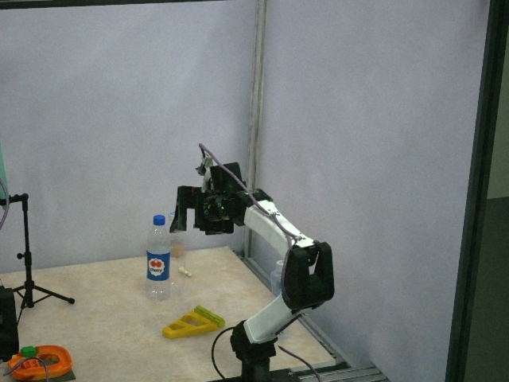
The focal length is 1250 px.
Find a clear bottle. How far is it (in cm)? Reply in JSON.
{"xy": [156, 256], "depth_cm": 315.0}
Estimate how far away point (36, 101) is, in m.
3.196
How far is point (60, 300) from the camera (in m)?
3.192
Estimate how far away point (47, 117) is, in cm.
322.3
